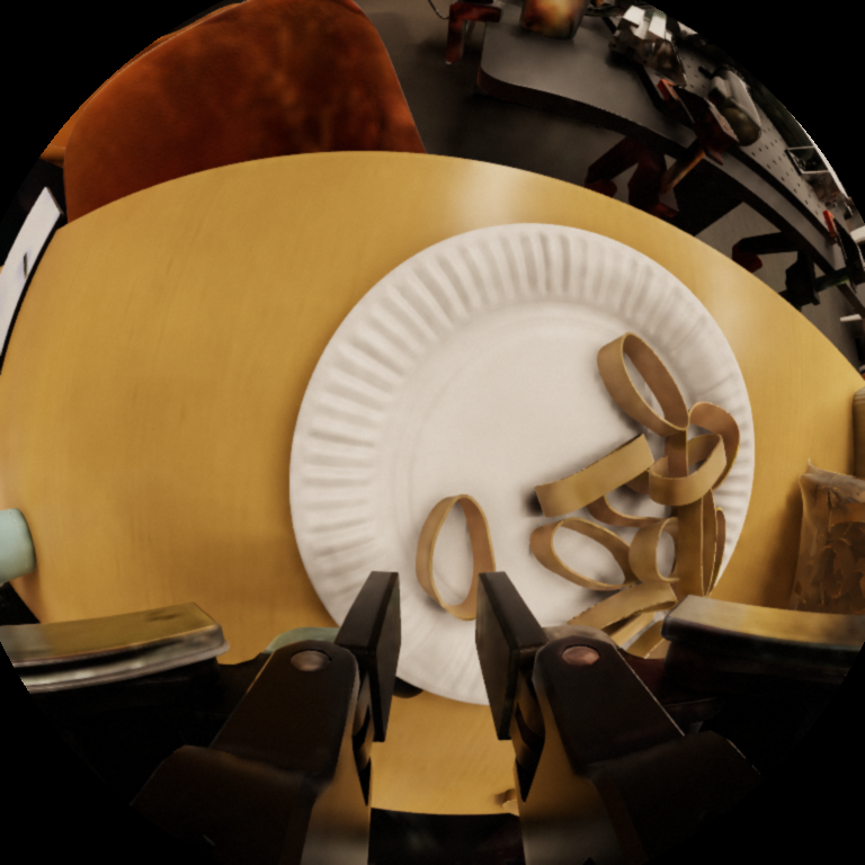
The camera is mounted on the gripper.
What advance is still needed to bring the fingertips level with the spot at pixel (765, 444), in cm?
About 5.6 cm.
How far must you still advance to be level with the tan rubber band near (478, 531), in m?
About 0.048 m.
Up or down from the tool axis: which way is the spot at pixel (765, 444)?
Up.
